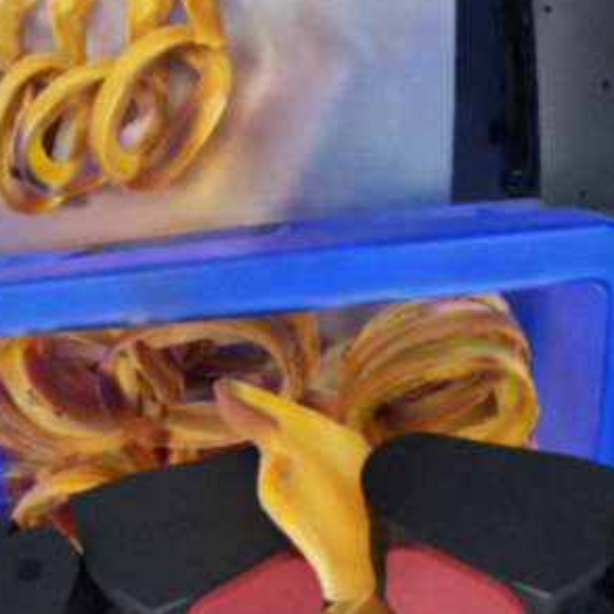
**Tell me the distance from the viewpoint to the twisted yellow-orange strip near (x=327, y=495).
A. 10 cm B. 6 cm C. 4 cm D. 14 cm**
A

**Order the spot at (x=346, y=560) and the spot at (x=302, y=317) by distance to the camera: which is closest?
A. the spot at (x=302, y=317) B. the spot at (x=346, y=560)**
B

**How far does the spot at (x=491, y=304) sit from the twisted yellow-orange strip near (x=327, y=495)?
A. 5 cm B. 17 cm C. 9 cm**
B

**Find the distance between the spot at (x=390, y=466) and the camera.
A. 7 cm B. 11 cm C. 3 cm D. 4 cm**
B

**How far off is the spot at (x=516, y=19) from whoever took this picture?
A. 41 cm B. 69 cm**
B

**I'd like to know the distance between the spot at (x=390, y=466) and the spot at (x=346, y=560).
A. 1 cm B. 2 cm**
B

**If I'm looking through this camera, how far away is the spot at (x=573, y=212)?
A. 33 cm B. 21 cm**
B

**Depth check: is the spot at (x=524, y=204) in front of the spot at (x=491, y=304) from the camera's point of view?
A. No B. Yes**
A

